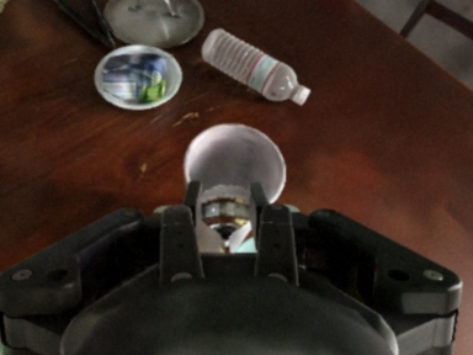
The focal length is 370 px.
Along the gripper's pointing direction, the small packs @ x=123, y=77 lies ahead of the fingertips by 0.358 m.
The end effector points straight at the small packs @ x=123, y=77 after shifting 0.148 m to the left and 0.048 m up.
